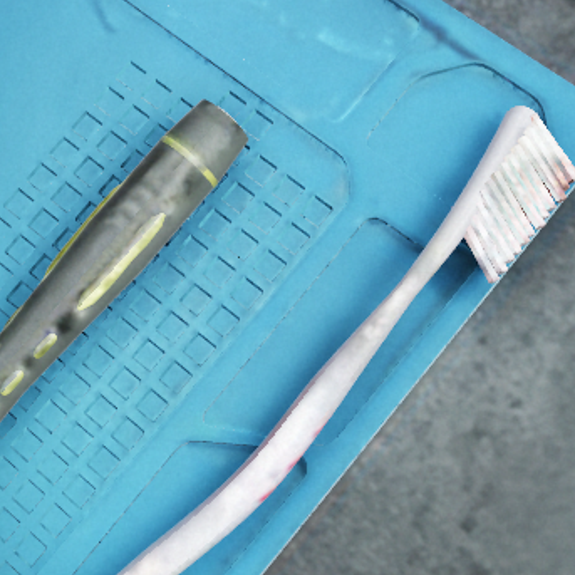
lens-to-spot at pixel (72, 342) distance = 276 mm
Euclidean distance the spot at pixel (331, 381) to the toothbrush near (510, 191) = 54 mm
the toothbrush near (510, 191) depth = 259 mm
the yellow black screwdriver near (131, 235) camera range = 263 mm
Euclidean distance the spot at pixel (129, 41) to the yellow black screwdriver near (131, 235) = 56 mm
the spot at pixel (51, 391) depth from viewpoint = 272 mm
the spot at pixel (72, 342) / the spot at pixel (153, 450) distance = 31 mm
